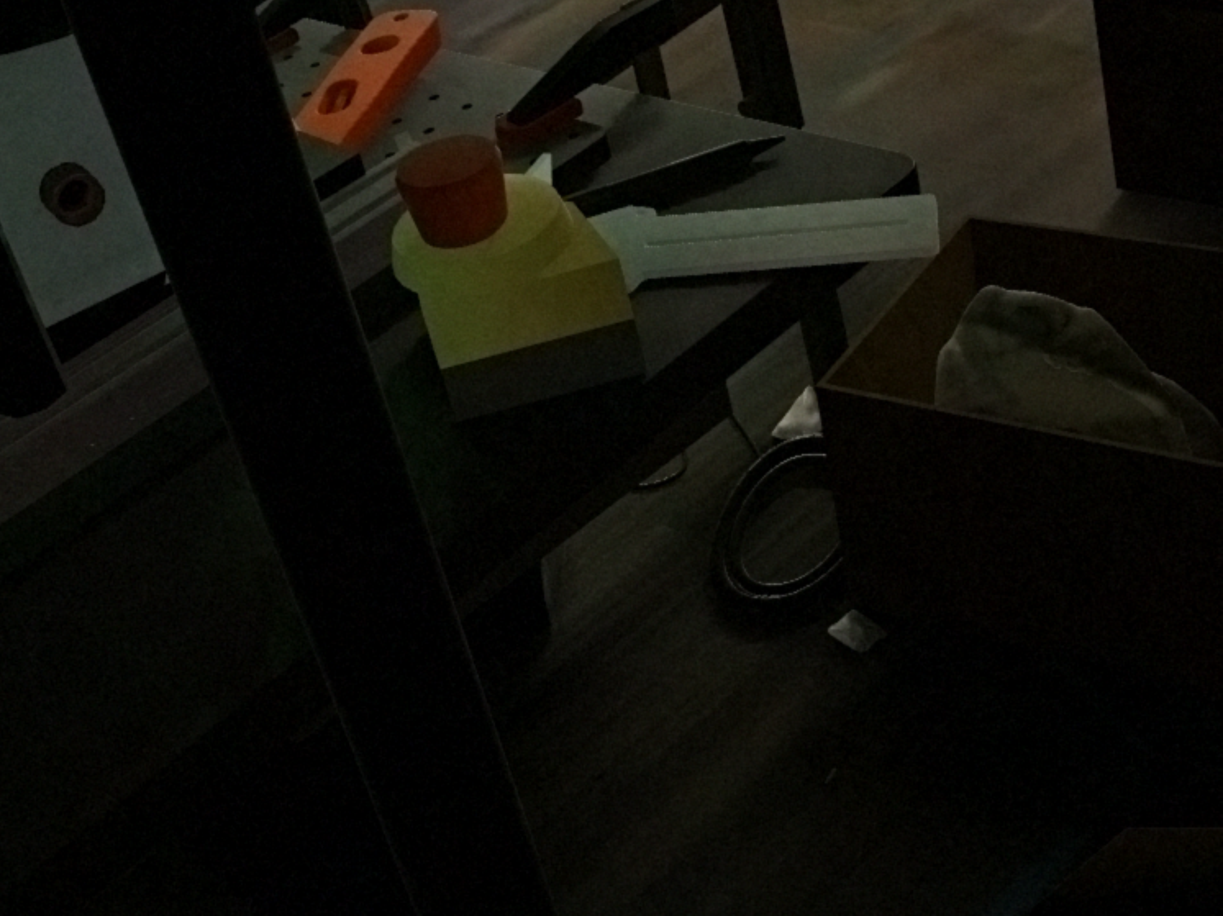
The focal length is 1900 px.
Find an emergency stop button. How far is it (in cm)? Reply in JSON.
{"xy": [500, 285], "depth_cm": 69.9}
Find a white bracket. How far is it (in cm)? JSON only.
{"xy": [848, 230], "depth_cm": 75.8}
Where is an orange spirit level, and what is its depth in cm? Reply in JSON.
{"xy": [386, 38], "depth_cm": 98.7}
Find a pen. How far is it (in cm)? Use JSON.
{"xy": [733, 156], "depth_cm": 82.8}
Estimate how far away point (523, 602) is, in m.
1.753
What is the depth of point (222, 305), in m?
0.373
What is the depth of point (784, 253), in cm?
75.7
